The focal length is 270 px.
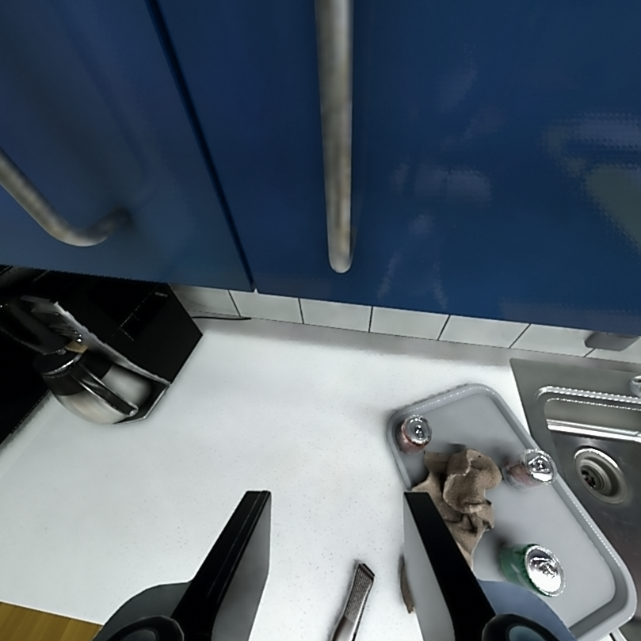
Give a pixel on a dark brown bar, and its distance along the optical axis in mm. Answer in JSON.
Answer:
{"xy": [341, 640], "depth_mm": 472}

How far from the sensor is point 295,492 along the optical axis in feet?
1.997

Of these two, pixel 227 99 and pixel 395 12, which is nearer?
pixel 395 12

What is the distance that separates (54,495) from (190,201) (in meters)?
0.816

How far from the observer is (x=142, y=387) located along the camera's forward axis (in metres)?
0.718

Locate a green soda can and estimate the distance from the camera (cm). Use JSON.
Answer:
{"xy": [528, 571], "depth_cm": 42.4}

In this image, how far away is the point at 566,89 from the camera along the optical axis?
0.061 m

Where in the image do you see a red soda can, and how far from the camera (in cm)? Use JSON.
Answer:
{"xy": [410, 441], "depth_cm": 54.5}

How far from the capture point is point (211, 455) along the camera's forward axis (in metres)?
0.665

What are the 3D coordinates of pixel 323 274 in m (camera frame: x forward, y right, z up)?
(0.137, 0.003, 0.025)

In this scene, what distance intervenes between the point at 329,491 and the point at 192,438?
332 mm

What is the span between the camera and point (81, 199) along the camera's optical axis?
0.432 feet

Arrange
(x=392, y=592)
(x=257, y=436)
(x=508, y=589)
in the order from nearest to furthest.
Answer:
(x=508, y=589) < (x=392, y=592) < (x=257, y=436)

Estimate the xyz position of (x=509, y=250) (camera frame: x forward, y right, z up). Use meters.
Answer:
(0.103, 0.079, 0.030)

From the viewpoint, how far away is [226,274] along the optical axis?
0.507 ft

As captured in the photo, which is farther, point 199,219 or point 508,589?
point 199,219

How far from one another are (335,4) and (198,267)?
5.28 inches

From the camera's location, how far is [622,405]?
0.640 meters

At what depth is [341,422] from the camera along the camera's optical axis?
0.678 metres

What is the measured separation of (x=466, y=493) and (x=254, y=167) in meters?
0.656

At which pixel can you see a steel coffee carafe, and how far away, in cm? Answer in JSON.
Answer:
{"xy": [103, 393], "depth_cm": 59.0}
